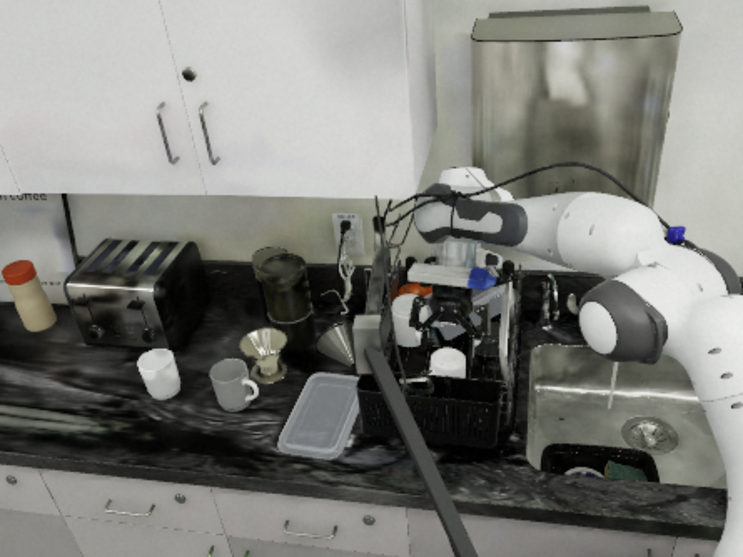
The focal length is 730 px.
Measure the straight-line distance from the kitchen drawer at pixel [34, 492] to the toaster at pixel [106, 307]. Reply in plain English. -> ~1.4 ft
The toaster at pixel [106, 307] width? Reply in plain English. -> It's about 1.2 ft across.
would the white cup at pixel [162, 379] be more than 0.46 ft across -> no
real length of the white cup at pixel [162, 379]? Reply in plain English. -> Around 0.4 ft long.
